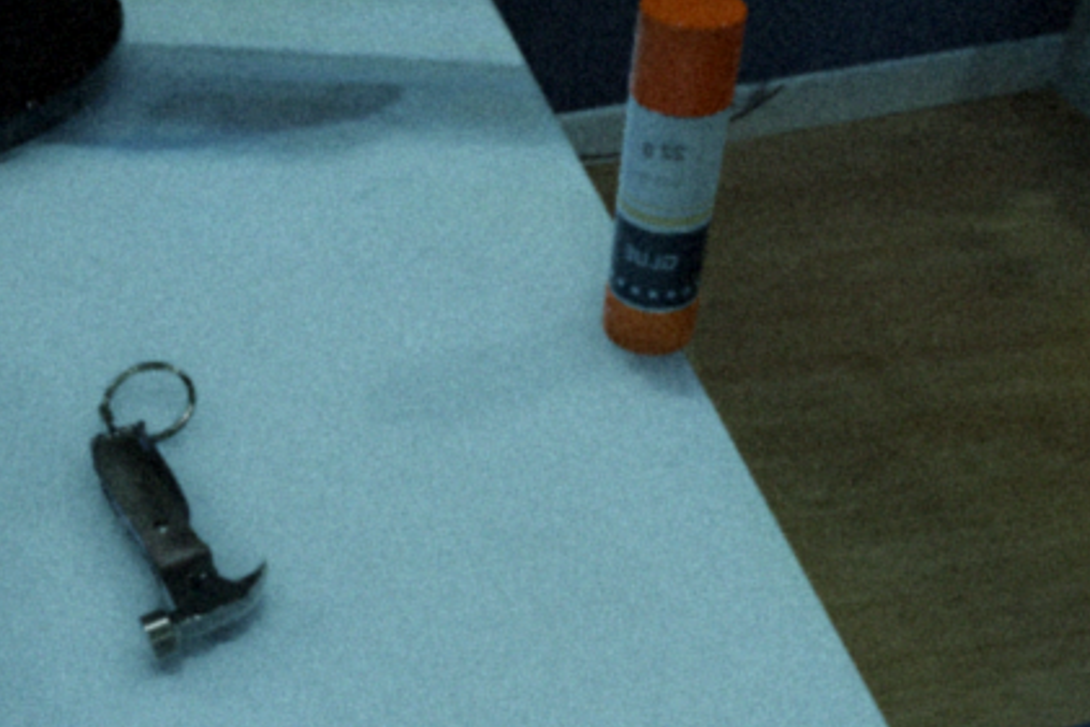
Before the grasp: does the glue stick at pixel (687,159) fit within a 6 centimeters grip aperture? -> Yep
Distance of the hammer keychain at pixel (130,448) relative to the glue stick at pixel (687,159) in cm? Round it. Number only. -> 16
